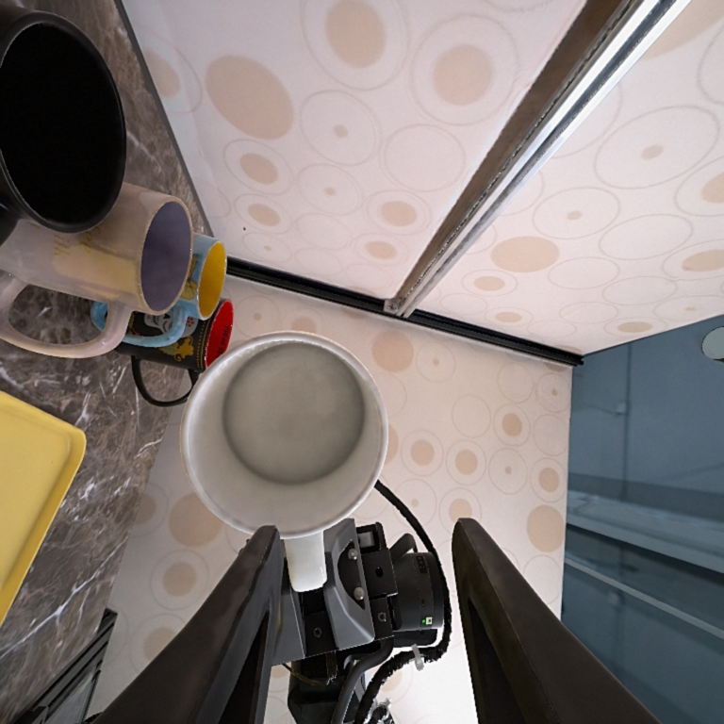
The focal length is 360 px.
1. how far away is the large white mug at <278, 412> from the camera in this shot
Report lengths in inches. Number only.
8.6
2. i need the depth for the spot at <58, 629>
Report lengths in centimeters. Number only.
47.5
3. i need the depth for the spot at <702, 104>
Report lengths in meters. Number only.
0.336
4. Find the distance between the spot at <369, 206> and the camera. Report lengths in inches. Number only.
22.7
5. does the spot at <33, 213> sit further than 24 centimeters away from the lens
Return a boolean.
false
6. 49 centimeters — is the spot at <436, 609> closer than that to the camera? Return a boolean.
true
